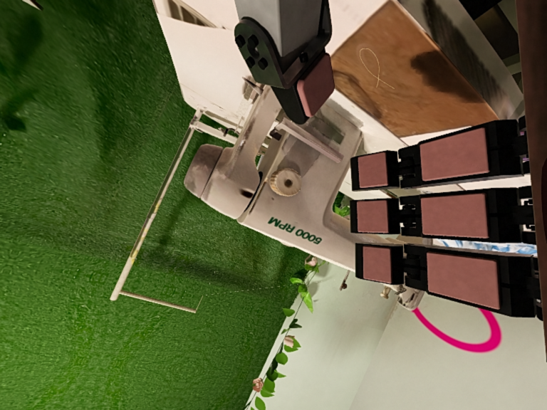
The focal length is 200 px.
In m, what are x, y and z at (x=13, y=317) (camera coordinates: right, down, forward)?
(-0.740, 0.320, 0.574)

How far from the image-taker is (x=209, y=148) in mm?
279

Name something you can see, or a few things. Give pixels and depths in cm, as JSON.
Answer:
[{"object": "thread stand", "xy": [152, 213], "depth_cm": 53.9}, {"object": "sewing machine handwheel", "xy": [205, 152], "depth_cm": 27.2}]

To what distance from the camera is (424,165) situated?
125mm

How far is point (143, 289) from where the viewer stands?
27.22 inches

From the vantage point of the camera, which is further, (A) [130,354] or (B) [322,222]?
(A) [130,354]

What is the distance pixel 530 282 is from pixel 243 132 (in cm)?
26.4

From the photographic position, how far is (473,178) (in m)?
0.108

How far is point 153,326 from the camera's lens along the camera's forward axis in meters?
0.727

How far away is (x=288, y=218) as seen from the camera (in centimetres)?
30.7

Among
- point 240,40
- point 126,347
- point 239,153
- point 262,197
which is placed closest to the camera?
point 240,40

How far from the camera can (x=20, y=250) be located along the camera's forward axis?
0.546 metres

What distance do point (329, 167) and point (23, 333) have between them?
973mm

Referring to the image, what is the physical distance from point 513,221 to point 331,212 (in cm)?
25.1

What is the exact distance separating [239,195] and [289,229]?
3.78 inches

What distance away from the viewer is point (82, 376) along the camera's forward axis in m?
0.682

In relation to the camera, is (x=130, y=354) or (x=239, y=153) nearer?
(x=239, y=153)

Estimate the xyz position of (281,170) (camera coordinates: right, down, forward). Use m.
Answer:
(0.011, -0.046, 0.266)
